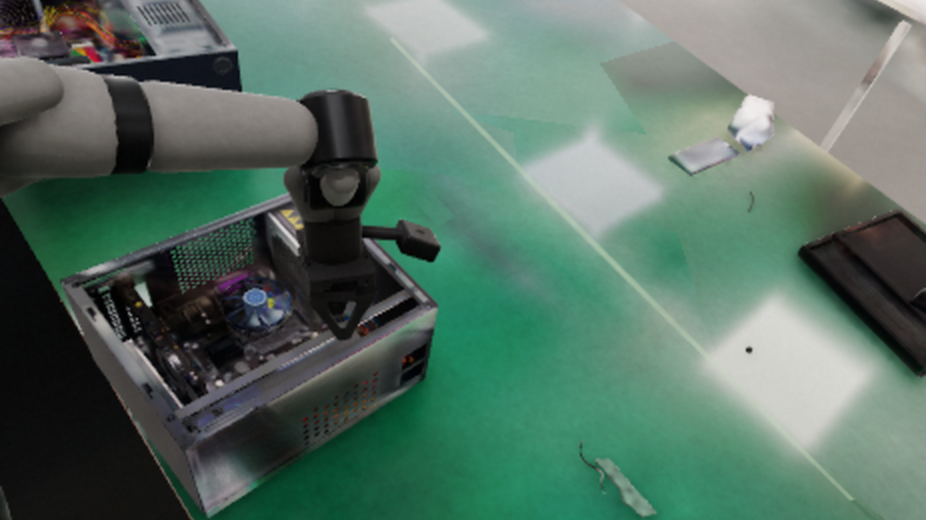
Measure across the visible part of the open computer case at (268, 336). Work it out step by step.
True size ~ 32.6 cm
Edge pixels: (198, 226), (333, 437)
Apparent size = sqrt((333 - 198)**2 + (437 - 226)**2) = 250 px
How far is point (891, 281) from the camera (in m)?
1.41
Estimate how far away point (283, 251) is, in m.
0.95
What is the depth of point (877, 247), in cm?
148.0
